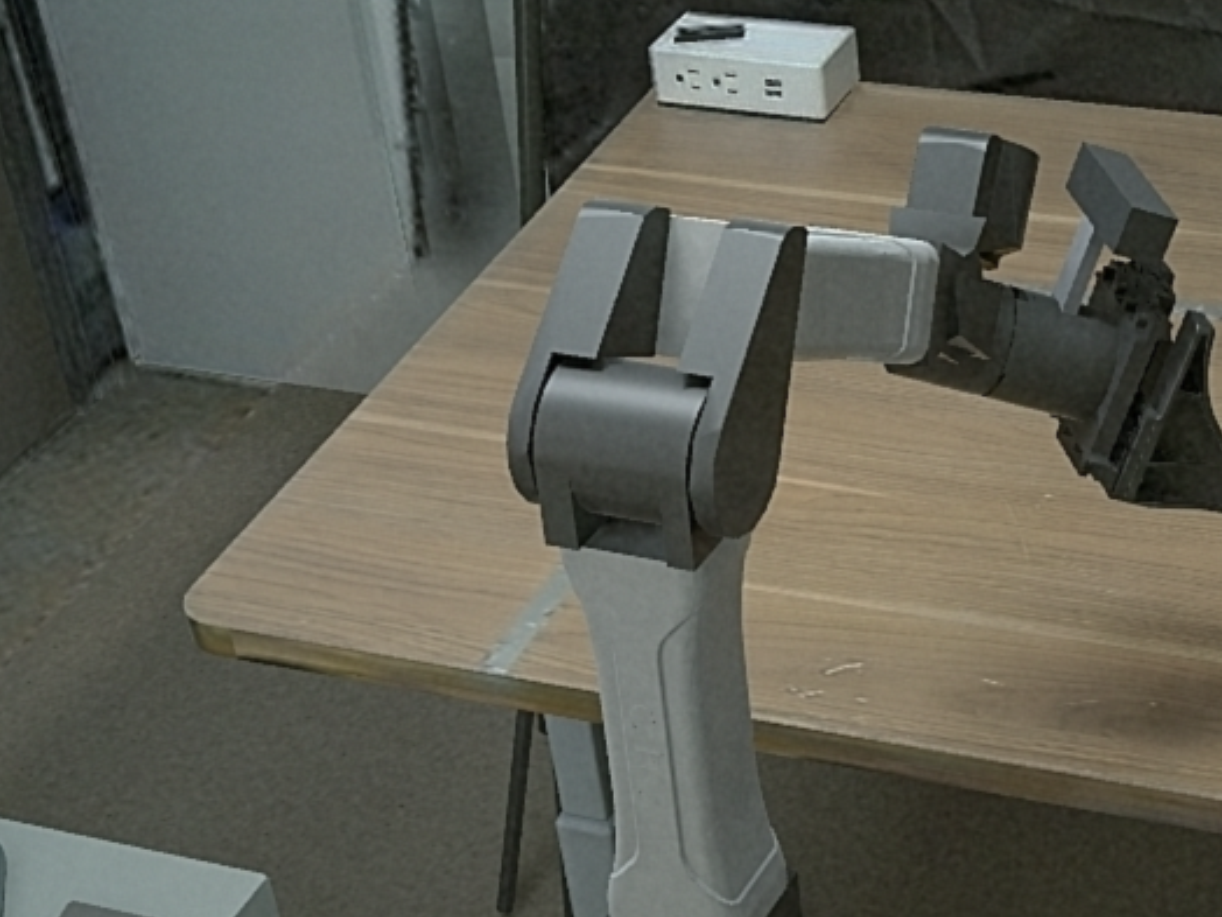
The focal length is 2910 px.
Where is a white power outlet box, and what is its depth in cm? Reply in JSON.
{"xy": [759, 68], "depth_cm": 215.2}
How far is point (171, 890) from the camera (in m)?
2.46
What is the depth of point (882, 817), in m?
2.84
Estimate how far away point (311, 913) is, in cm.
278.9
